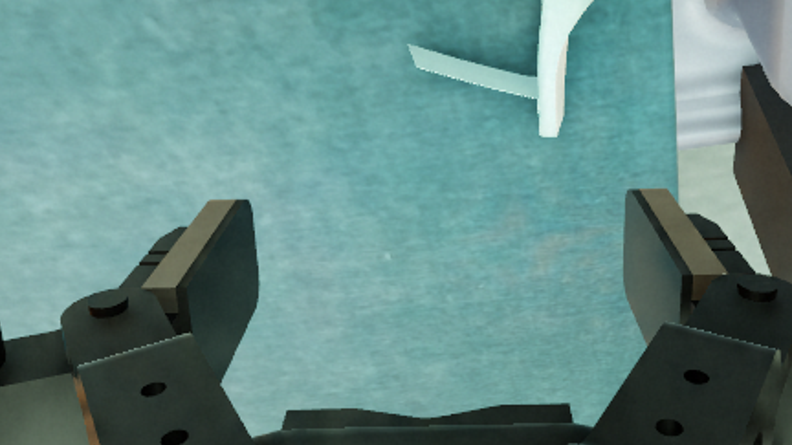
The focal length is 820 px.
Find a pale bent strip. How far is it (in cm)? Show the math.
Location: (446, 65)
Opposite edges: (408, 48), (538, 93)
Size in pixels = sqrt((538 - 408)^2 + (93 - 48)^2) = 138 px
Real size: about 5.8 cm
Depth = focal length * real size / size in pixels = 820 * 5.8 / 138 = 34.5 cm
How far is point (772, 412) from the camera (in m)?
0.089
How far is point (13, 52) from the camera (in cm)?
34.6
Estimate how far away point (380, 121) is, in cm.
36.8
